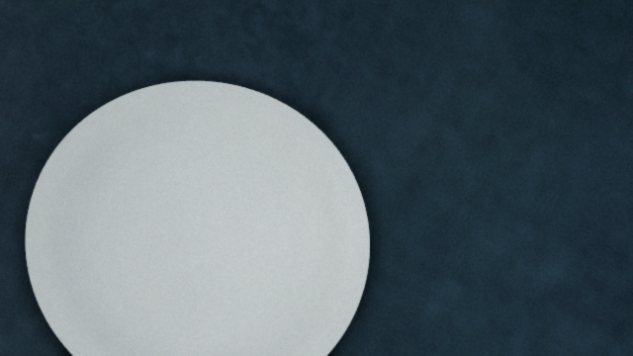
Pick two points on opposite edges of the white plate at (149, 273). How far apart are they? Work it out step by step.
True size ≈ 20.7 cm
Opposite edges: (26, 218), (367, 218)
Size in the image = 367 - 26 = 341 px
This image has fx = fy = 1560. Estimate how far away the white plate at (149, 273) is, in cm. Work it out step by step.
Depth = focal length * true size / size in the image = 1560 * 20.7 / 341 = 94.7 cm
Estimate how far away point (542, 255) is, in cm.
98.6
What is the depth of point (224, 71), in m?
0.99
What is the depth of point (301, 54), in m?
1.00
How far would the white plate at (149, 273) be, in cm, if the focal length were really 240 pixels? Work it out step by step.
Depth = focal length * true size / size in the image = 240 * 20.7 / 341 = 14.6 cm
